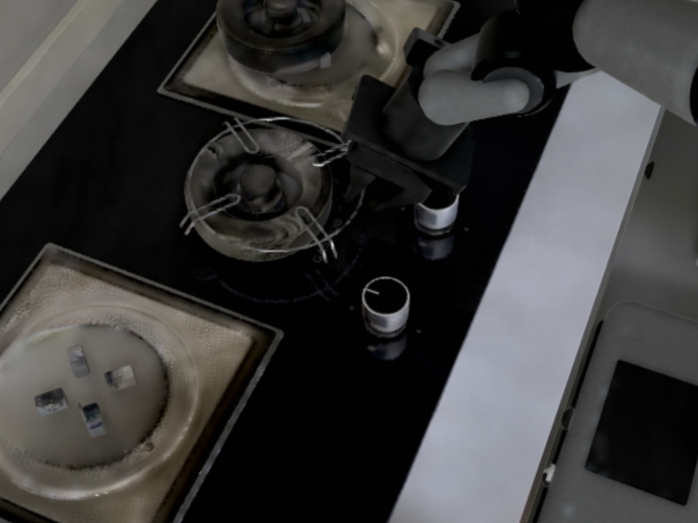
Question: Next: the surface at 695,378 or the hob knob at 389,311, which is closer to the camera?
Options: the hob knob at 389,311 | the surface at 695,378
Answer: the hob knob at 389,311

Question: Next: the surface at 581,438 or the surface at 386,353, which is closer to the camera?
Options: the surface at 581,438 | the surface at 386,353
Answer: the surface at 386,353

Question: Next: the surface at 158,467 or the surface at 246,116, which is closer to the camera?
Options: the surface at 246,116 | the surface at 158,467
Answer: the surface at 158,467

